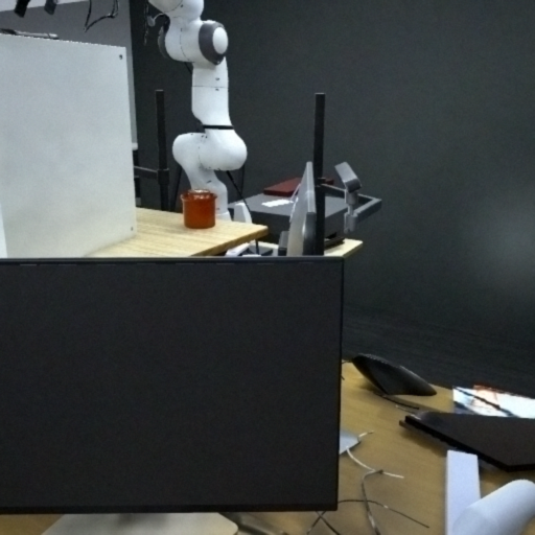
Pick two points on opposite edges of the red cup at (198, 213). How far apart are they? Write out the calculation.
True size ≈ 7.6 cm
Edges: (198, 198), (198, 229)
Size in pixels = 229 - 198 = 31 px
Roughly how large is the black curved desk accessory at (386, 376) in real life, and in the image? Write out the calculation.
True size ≈ 17.8 cm
Edges: (351, 359), (425, 395)
Size in pixels = sqrt((425 - 351)^2 + (395 - 359)^2) = 82 px
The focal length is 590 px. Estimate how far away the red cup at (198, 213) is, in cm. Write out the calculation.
Depth = focal length * true size / size in pixels = 590 * 7.6 / 31 = 144.6 cm
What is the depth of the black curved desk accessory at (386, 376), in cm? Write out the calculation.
Depth = focal length * true size / size in pixels = 590 * 17.8 / 82 = 128.1 cm
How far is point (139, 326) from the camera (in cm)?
70.2
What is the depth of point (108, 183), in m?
1.254
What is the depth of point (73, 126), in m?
1.136
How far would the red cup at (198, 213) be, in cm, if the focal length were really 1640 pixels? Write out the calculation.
Depth = focal length * true size / size in pixels = 1640 * 7.6 / 31 = 402.1 cm
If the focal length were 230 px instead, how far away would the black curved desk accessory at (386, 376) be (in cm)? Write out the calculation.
Depth = focal length * true size / size in pixels = 230 * 17.8 / 82 = 49.9 cm
